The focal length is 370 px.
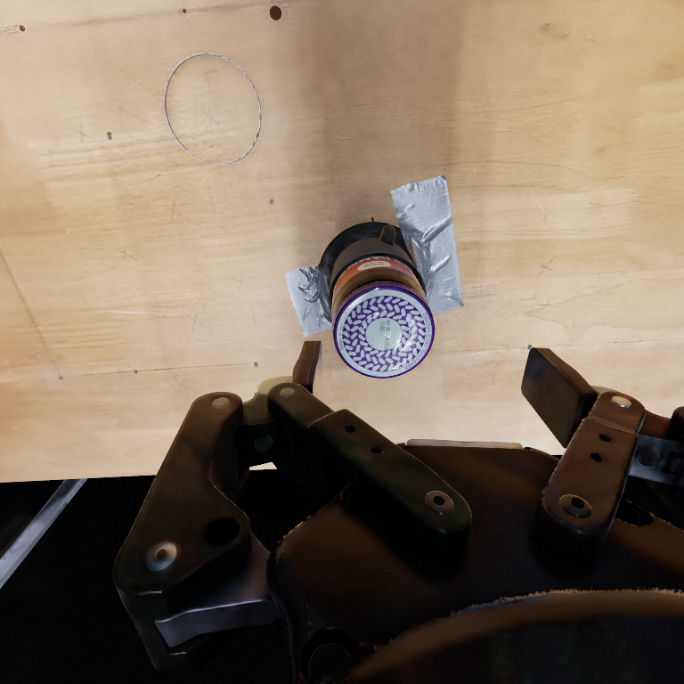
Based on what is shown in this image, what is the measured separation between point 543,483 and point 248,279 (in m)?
0.329

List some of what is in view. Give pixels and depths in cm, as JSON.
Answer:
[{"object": "black bottle holder", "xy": [363, 240], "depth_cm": 33.4}]

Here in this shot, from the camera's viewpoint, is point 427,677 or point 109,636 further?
point 109,636

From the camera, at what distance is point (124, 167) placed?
0.329 meters

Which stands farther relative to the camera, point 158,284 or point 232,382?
point 232,382

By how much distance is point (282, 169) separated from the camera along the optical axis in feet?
1.073

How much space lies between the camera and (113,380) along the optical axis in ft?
1.382

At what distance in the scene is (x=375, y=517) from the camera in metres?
0.077

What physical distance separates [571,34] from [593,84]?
0.041m

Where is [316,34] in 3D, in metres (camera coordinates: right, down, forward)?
(-0.019, -0.236, 0.287)

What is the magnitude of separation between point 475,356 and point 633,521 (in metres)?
0.333

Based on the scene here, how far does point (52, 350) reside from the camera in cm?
40.6

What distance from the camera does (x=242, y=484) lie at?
0.368 ft

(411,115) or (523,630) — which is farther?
(411,115)

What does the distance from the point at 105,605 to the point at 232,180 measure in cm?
68.8

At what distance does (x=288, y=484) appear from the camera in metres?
0.805

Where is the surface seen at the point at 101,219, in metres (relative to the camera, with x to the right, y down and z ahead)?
(-0.224, -0.114, 0.348)

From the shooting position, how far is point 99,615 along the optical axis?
0.587 m
